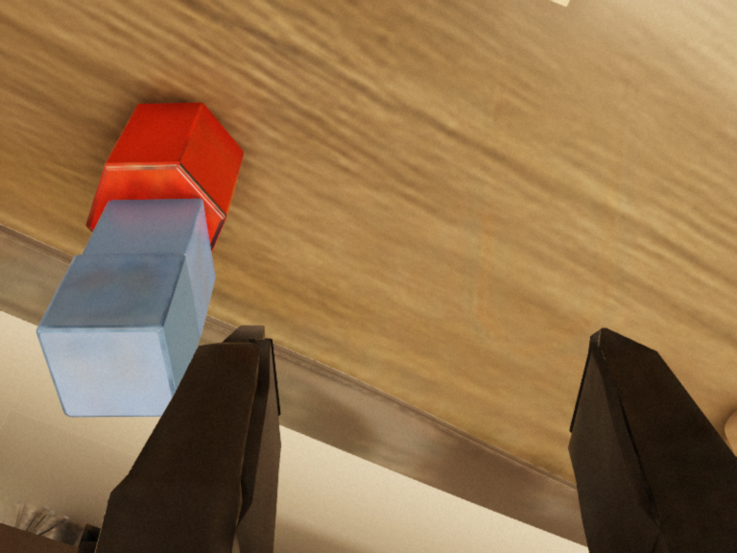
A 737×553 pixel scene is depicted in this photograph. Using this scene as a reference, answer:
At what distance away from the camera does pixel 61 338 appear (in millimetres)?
179

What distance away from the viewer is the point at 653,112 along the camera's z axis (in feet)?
0.837

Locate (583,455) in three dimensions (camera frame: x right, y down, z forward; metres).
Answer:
(0.035, 0.029, 0.126)

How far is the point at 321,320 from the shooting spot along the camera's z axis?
0.307 metres

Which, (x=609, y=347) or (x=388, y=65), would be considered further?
(x=388, y=65)

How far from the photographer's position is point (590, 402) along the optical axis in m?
0.122

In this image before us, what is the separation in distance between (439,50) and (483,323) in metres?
0.113

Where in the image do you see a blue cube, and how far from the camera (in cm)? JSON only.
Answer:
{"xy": [149, 331], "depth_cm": 17.8}

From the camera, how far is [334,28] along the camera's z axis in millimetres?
238

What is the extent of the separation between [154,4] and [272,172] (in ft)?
0.213

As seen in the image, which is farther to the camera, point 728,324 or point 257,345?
point 728,324

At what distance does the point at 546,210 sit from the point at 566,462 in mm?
138

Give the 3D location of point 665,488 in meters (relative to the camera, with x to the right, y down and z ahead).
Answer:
(0.038, 0.027, 0.100)

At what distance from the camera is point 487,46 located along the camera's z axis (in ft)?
0.793

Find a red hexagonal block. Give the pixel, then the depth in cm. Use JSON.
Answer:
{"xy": [170, 149], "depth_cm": 22.6}

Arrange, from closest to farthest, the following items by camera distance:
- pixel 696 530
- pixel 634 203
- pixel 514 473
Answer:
1. pixel 696 530
2. pixel 634 203
3. pixel 514 473

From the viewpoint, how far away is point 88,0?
0.764ft

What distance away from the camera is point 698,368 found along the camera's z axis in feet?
1.061
